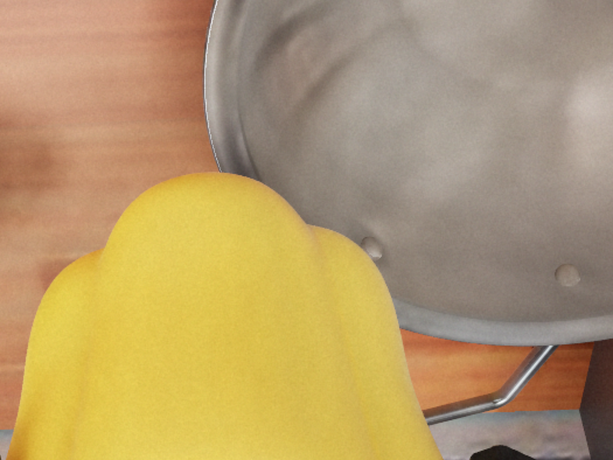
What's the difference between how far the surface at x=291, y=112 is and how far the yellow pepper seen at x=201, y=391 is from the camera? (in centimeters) The distance from the camera to the surface at x=291, y=112 exceeds that to the yellow pepper seen at x=201, y=391 by 7.2 centimeters.
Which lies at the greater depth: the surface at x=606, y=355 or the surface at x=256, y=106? Comparing the surface at x=256, y=106 and the surface at x=606, y=355, the more distant object is the surface at x=606, y=355.
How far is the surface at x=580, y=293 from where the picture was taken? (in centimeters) In camera coordinates, the surface at x=580, y=293 has a depth of 18.3 centimeters.
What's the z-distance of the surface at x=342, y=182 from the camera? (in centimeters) Seen from the camera, the surface at x=342, y=182 lies at a depth of 17.8 centimeters.
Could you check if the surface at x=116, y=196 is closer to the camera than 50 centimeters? Yes.
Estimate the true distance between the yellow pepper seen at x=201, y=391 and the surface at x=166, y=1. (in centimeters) The estimated distance from the surface at x=166, y=1 to the yellow pepper seen at x=201, y=391 is 9.0 centimeters.
